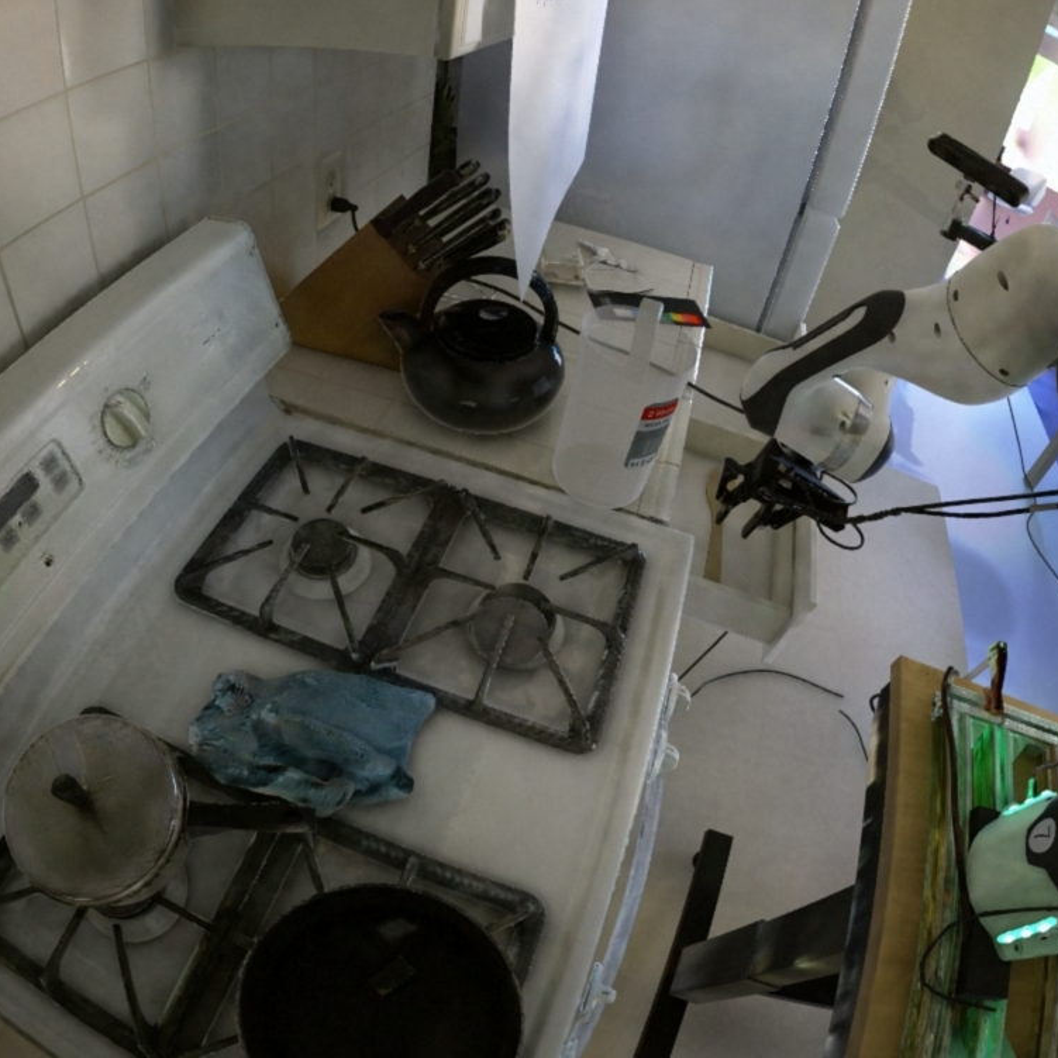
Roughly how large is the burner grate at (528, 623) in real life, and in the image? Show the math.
True size ≈ 23.1 cm
Edge pixels: (407, 583), (624, 655)
Size in the image = √((624 − 407)² + (655 − 583)²) = 229 px
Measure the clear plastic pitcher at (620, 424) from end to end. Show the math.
True size ≈ 24.7 cm
Edge pixels: (603, 508), (648, 298)
Size in the image = √((648 − 603)² + (508 − 298)²) = 215 px
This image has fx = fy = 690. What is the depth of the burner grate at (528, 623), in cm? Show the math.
Depth = focal length × true size / size in the image = 690 × 23.1 / 229 = 69.6 cm
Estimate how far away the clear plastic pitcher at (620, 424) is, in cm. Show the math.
Depth = focal length × true size / size in the image = 690 × 24.7 / 215 = 79.3 cm
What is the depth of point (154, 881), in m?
0.416
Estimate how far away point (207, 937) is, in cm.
45.3
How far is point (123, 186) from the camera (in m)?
0.586
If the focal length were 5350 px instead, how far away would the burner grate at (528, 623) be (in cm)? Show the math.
Depth = focal length × true size / size in the image = 5350 × 23.1 / 229 = 539.7 cm
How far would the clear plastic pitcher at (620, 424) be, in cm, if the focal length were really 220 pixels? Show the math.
Depth = focal length × true size / size in the image = 220 × 24.7 / 215 = 25.3 cm
